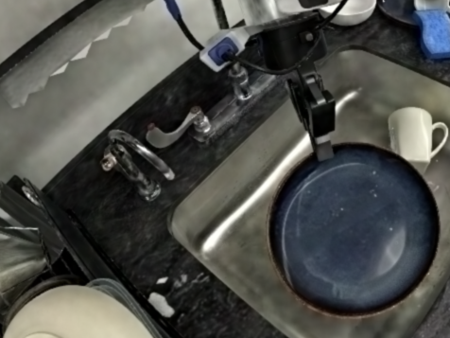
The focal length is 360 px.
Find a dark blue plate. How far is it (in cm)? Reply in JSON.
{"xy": [367, 244], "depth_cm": 42.9}
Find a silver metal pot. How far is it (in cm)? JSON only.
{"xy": [12, 275], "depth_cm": 29.8}
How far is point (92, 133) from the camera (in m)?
0.53
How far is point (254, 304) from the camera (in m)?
0.57
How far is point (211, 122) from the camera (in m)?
0.62
